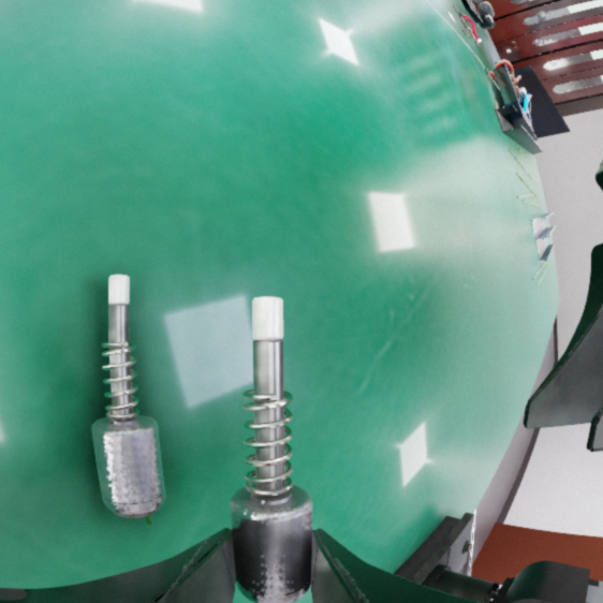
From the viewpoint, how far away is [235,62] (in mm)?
164

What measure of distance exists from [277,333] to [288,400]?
0.02 metres

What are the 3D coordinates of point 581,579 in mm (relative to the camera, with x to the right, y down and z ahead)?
(224, 216, 152)

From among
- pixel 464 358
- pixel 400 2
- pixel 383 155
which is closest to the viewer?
pixel 383 155

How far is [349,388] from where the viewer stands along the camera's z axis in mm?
207

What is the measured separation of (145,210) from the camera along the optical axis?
12.8 centimetres

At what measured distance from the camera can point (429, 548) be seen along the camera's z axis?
0.880ft

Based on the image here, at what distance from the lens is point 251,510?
0.07 metres

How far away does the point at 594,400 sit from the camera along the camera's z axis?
13.2 centimetres

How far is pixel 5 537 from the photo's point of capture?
0.07 metres

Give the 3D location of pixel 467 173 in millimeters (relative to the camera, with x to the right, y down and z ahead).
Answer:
(224, -173, 420)

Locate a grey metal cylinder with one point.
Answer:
(260,526)

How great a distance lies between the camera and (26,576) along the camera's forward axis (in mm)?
74

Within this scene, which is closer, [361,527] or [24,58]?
[24,58]

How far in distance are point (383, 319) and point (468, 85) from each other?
1.945 feet

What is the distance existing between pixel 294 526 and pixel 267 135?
0.18 meters

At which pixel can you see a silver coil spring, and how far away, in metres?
(278, 442), 0.076 metres

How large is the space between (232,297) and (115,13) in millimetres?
156

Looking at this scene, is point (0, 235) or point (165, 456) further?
point (165, 456)
